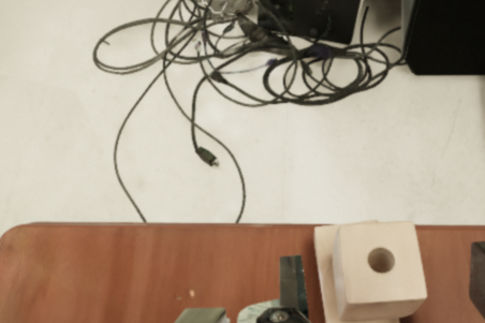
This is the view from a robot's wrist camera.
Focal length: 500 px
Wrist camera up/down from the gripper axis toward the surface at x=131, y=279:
down
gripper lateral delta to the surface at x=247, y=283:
50 millimetres left
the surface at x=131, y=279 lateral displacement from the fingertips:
103 millimetres left
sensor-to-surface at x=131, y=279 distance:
226 millimetres
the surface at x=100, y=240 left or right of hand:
left
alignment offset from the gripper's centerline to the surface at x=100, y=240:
119 millimetres left and 14 millimetres down
